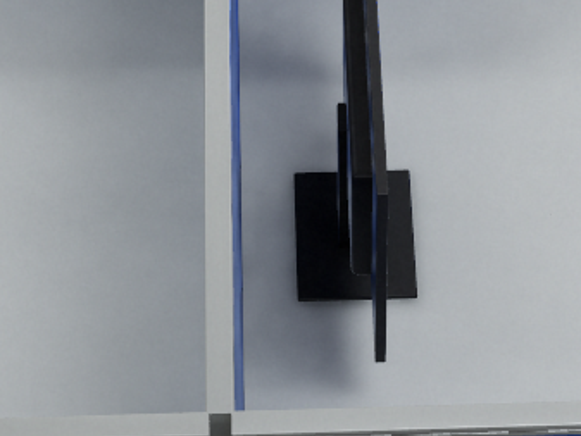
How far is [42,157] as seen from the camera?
3799mm

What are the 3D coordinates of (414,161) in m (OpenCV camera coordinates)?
(0.172, -0.079, 3.783)

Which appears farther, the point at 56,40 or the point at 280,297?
the point at 56,40

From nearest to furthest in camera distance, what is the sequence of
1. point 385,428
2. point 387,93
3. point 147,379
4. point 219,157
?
point 385,428 < point 219,157 < point 147,379 < point 387,93

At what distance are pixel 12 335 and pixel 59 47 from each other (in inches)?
20.23

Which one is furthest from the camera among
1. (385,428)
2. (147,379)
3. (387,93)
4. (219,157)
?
(387,93)

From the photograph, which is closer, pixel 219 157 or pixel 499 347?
pixel 219 157

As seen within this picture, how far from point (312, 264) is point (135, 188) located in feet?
0.928

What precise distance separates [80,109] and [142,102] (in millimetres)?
88

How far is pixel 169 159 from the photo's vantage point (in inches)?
149.33

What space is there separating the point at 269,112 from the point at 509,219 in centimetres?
38.3

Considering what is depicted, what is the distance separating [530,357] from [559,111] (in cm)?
43.1

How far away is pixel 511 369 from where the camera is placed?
3559mm

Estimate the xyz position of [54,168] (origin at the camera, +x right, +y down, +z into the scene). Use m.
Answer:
(-0.328, -0.069, 3.787)

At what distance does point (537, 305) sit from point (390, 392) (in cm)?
24.1

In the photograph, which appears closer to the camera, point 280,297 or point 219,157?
point 219,157

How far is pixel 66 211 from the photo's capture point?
3.739 meters

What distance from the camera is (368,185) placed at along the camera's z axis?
3.360 m

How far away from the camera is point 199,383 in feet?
11.660

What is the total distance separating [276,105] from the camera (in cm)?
385.1

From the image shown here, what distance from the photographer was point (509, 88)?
152.10 inches

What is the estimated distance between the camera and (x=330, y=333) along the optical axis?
141.76 inches

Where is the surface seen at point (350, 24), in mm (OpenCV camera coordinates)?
(78, -249, 3510)
